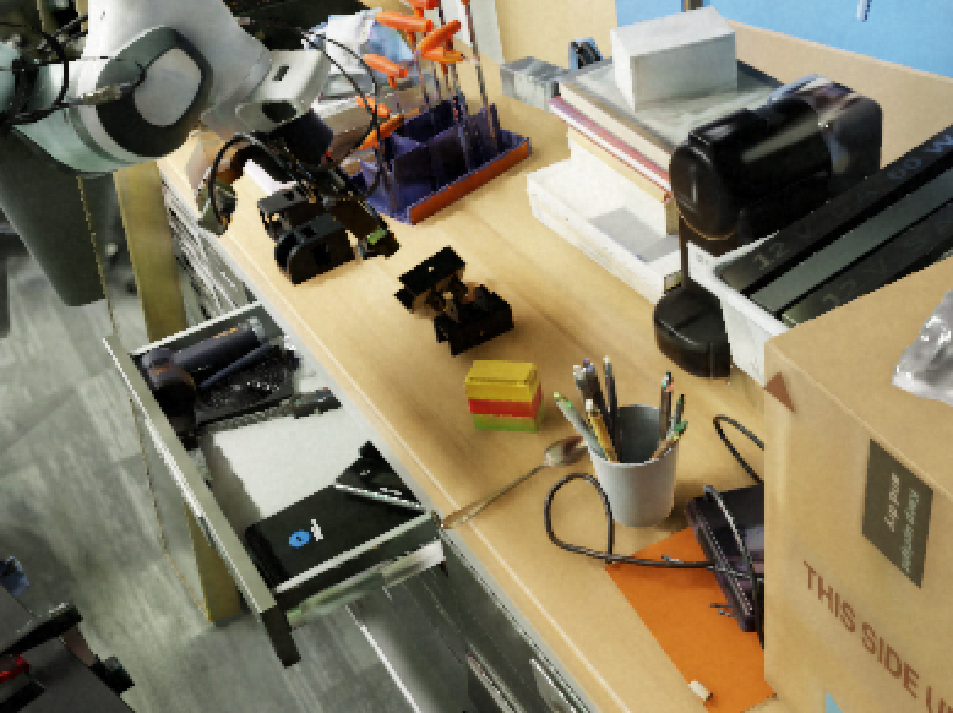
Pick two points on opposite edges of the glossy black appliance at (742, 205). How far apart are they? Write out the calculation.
Physical size ≈ 28.2 cm
Endpoints: (654, 327), (833, 81)
Apparent size = √((833 - 654)² + (327 - 81)²) = 304 px
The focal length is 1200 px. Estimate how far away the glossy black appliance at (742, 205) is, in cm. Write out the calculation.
Distance = focal length × physical size / apparent size = 1200 × 28.2 / 304 = 111.3 cm
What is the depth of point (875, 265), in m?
1.00
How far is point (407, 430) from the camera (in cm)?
116.8
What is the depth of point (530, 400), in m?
1.11
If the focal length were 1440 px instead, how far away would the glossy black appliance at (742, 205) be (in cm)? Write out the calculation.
Distance = focal length × physical size / apparent size = 1440 × 28.2 / 304 = 133.6 cm
